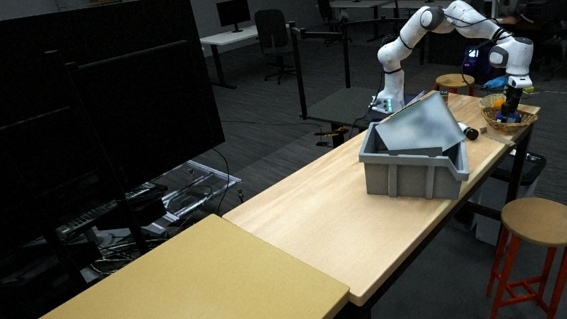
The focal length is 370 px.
[INFO] the stool at (518, 213) z-depth (feet): 5.5
[INFO] the brown basket at (493, 122) z-depth (feet): 5.3
[INFO] the grey plastic storage bin at (430, 179) z-depth (feet): 3.9
[INFO] the grey flat slab at (433, 119) z-depth (feet): 4.4
[INFO] the grey flat slab at (433, 119) longest visible dimension (feet): 0.8
[INFO] the grey flat slab at (433, 119) width (feet): 0.6
[INFO] the brown basket at (493, 122) / the stool at (518, 213) distance (feet): 1.4
